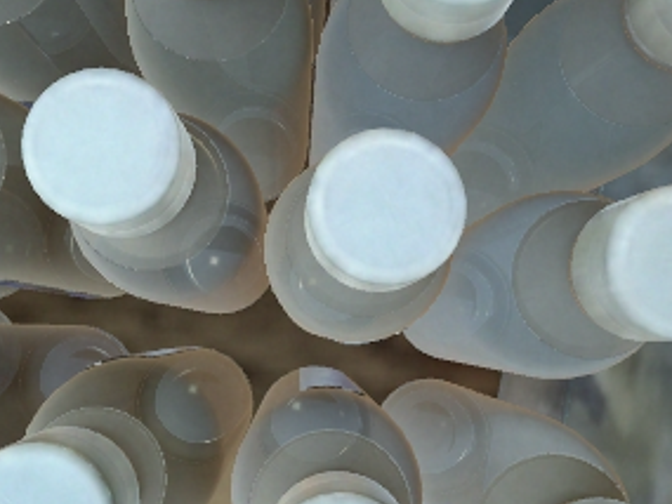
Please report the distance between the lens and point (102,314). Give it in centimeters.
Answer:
31.8 centimeters.
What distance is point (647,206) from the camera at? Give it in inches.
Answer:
5.0 inches.
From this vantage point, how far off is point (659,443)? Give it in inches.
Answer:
7.2 inches.
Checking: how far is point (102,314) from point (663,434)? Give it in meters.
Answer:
0.256 meters.
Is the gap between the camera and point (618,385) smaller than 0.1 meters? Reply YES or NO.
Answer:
NO.
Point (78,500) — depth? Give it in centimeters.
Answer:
11.4 centimeters.
